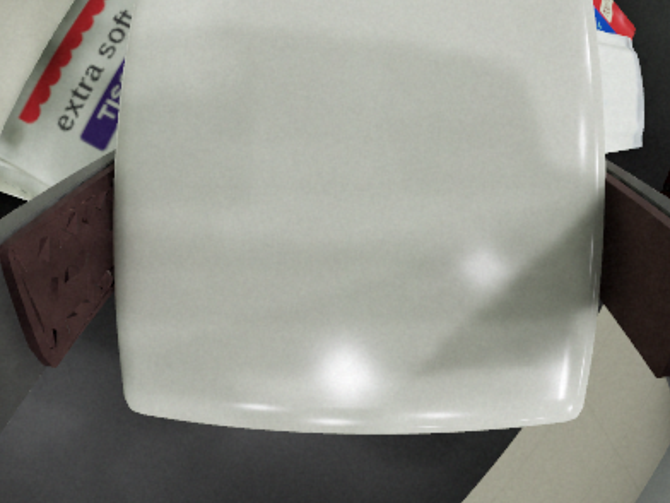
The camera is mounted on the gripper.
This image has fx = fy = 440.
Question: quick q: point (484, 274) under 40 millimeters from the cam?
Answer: Nope

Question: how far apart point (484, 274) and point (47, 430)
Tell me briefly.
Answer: The distance from point (484, 274) to point (47, 430) is 188 millimeters.

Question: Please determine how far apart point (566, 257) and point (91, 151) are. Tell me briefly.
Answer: The segment joining point (566, 257) and point (91, 151) has a length of 136 millimeters.

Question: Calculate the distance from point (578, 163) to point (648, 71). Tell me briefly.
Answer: From point (578, 163) to point (648, 71) it is 350 millimeters.

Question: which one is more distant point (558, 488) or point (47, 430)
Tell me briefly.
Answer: For point (558, 488) versus point (47, 430), the deeper object is point (558, 488).

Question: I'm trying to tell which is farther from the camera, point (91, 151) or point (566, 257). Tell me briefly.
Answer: Of point (91, 151) and point (566, 257), the one farther from the camera is point (91, 151).

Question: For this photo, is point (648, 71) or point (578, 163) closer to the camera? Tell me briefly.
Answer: Between point (648, 71) and point (578, 163), the one closer to the camera is point (578, 163).

